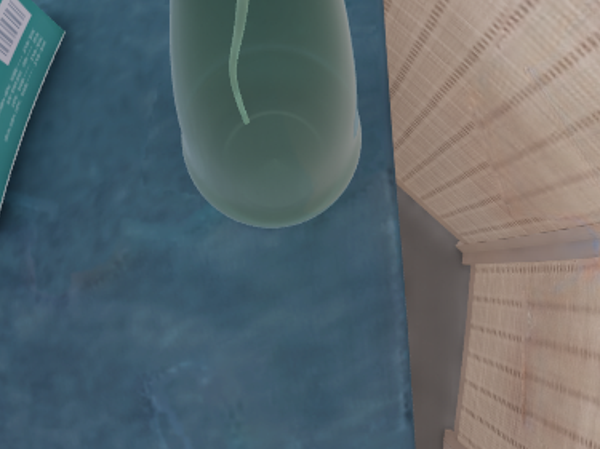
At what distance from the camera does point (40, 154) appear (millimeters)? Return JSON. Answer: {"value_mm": 295}
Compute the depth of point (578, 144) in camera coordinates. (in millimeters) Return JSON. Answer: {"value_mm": 426}
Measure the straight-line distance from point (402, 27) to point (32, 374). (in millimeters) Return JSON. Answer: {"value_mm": 529}
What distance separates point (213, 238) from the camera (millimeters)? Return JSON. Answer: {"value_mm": 294}
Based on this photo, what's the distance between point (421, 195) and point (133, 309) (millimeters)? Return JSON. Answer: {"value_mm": 772}
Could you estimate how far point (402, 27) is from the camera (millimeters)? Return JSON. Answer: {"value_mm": 507}
